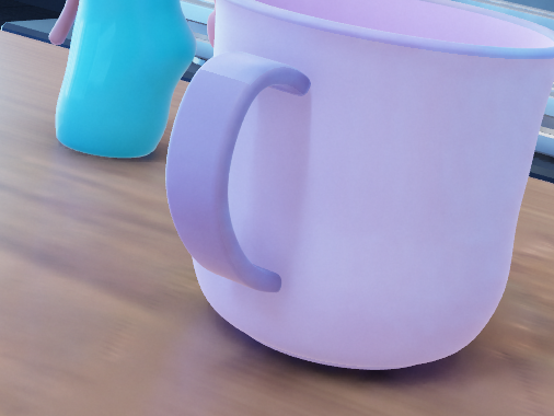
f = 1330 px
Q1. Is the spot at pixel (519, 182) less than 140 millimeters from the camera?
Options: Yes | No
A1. No

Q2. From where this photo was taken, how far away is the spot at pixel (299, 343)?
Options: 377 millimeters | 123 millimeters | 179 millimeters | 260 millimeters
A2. 179 millimeters

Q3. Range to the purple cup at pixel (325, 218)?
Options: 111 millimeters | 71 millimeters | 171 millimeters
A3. 171 millimeters

